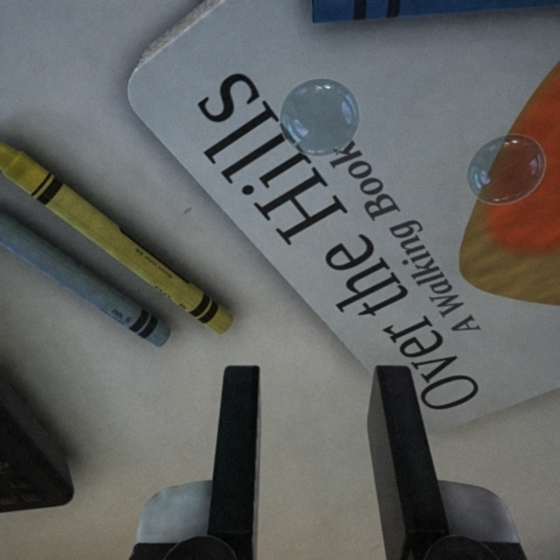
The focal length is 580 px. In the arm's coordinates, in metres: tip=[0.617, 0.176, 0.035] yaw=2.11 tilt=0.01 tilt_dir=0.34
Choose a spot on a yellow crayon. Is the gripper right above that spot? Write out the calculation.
Yellow crayon: pixel (9, 160)
Spot straight below the gripper: (307, 263)
Error right in the picture ≈ -0.079 m
Error up in the picture ≈ 0.026 m
Picture right, in the arm's axes = (cos(yaw), sin(yaw)) = (cos(2.11), sin(2.11)) = (-0.513, 0.858)
Picture up, in the arm's axes = (-sin(yaw), cos(yaw)) = (-0.858, -0.513)
Move = error right · picture right + error up · picture up = -0.079 · (-0.513, 0.858) + 0.026 · (-0.858, -0.513) = (0.018, -0.081) m
Target = tip + move = (0.617, 0.176) + (0.018, -0.081) = (0.635, 0.095) m
Length of the move = √(0.018² + (-0.081)²) = 0.083 m
Lined up (within 0.02 m)? 0.083 ≥ 0.02, so no
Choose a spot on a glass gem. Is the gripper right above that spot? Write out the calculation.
Glass gem: pixel (326, 108)
Spot straight below the gripper: (307, 263)
Error right in the picture ≈ 0.002 m
Error up in the picture ≈ 0.049 m
Picture right, in the arm's axes = (cos(yaw), sin(yaw)) = (cos(2.11), sin(2.11)) = (-0.513, 0.858)
Picture up, in the arm's axes = (-sin(yaw), cos(yaw)) = (-0.858, -0.513)
Move = error right · picture right + error up · picture up = 0.002 · (-0.513, 0.858) + 0.049 · (-0.858, -0.513) = (-0.043, -0.023) m
Target = tip + move = (0.617, 0.176) + (-0.043, -0.023) = (0.574, 0.153) m
Length of the move = √((-0.043)² + (-0.023)²) = 0.049 m
Lined up (within 0.02 m)? 0.049 ≥ 0.02, so no
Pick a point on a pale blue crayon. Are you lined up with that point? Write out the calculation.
Pale blue crayon: pixel (38, 248)
Spot straight below the gripper: (307, 263)
Error right in the picture ≈ -0.079 m
Error up in the picture ≈ -0.003 m
Picture right, in the arm's axes = (cos(yaw), sin(yaw)) = (cos(2.11), sin(2.11)) = (-0.513, 0.858)
Picture up, in the arm's axes = (-sin(yaw), cos(yaw)) = (-0.858, -0.513)
Move = error right · picture right + error up · picture up = -0.079 · (-0.513, 0.858) + (-0.003) · (-0.858, -0.513) = (0.043, -0.066) m
Target = tip + move = (0.617, 0.176) + (0.043, -0.066) = (0.660, 0.110) m
Length of the move = √(0.043² + (-0.066)²) = 0.079 m
Lined up (within 0.02 m)? 0.079 ≥ 0.02, so no
